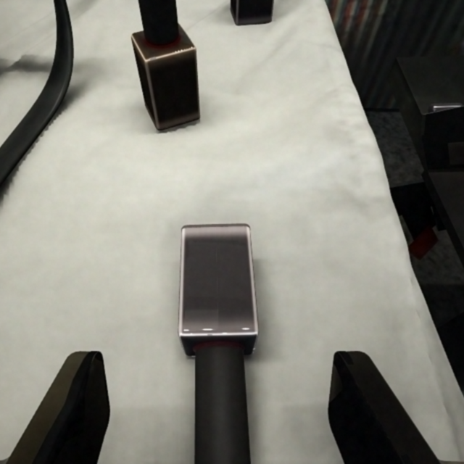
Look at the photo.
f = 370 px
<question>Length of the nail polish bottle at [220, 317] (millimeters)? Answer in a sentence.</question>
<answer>It measures roughly 44 mm.</answer>
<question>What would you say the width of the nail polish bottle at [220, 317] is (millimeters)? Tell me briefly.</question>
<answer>Best guess: 26 mm.</answer>
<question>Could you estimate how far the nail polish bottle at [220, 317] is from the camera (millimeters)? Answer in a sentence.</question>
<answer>The nail polish bottle at [220, 317] sits about 120 mm away.</answer>
